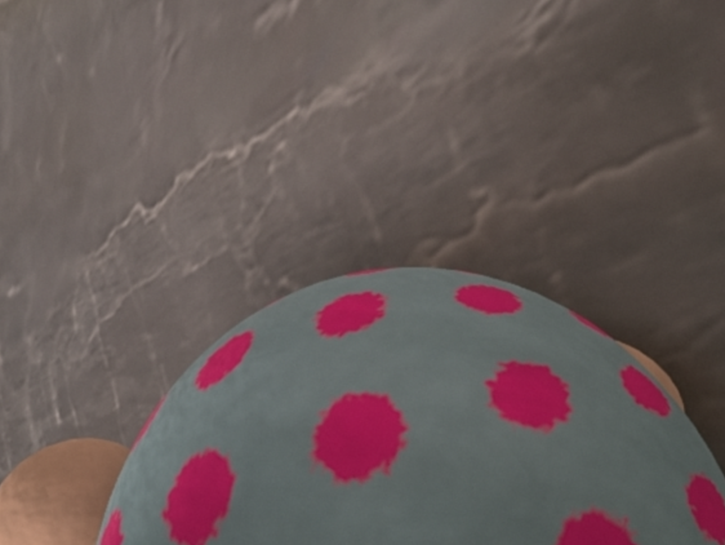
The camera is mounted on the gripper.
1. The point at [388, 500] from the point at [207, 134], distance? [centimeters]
~14.1 cm
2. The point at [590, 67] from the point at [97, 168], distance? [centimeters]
~14.6 cm
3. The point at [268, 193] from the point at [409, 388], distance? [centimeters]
~10.9 cm
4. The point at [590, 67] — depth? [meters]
~0.131 m
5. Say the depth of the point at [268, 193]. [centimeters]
~17.9 cm
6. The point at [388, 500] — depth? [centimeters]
~7.1 cm
